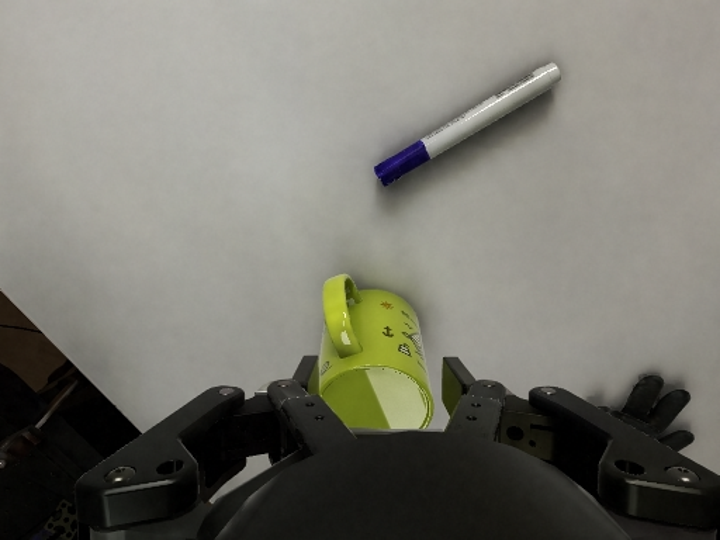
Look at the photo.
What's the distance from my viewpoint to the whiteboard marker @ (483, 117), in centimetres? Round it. ~27 centimetres
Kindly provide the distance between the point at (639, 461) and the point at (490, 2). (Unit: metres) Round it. ~0.26 metres
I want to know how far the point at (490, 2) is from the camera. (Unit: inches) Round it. ~10 inches
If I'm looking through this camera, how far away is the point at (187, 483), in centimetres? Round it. ~9 centimetres
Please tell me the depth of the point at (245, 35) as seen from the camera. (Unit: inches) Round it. ~10 inches
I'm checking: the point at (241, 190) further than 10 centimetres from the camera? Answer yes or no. yes
